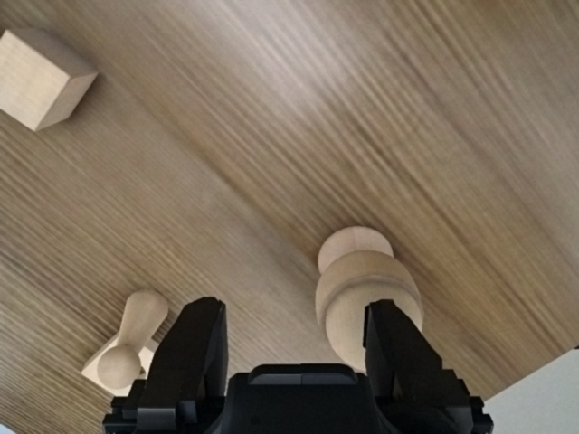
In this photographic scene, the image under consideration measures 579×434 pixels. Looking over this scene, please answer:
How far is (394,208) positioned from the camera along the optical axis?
0.809 feet

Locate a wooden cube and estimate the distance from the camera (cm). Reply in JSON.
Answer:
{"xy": [36, 61], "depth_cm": 18.7}

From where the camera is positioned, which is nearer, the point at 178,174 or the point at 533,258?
the point at 178,174

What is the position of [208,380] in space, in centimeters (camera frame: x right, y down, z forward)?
(-2.2, 4.5, 12.7)

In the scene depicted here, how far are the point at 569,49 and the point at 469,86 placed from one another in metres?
0.047

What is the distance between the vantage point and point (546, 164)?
0.237 meters

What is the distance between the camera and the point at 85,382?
294mm

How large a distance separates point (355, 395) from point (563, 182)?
0.209m

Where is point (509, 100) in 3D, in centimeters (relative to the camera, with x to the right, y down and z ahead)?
(10.7, -5.7, 22.4)

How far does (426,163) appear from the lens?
236 millimetres

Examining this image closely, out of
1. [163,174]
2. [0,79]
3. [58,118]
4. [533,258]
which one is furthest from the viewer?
[533,258]

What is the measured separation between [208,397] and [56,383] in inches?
8.58

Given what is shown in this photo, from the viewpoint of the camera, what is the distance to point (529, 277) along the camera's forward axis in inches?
10.42

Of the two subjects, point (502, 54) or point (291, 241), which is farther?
point (291, 241)

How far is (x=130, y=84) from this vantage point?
22.0 centimetres

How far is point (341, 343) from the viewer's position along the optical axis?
19.3cm

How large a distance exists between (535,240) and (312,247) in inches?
4.86

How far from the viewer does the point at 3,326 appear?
0.906 feet
